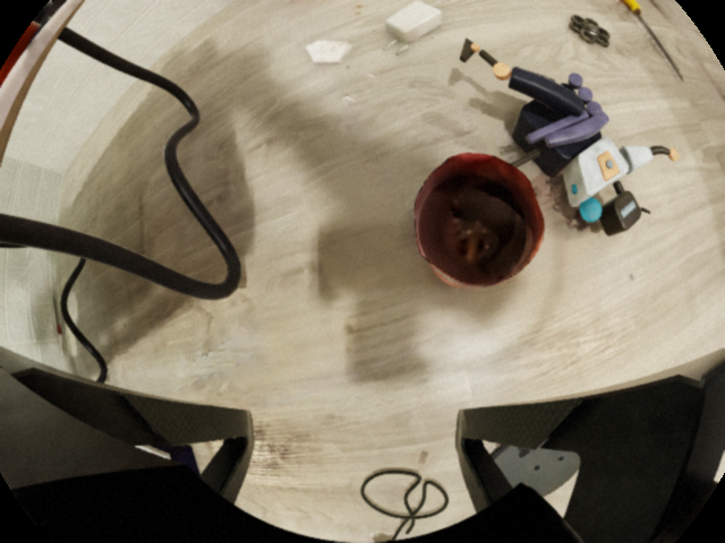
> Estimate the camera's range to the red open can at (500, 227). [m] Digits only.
0.13
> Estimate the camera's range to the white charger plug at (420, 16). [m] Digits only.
0.23
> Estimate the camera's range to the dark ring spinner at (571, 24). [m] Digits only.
0.19
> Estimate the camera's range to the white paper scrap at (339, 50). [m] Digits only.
0.27
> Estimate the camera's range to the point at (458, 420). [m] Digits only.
0.08
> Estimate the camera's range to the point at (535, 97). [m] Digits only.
0.15
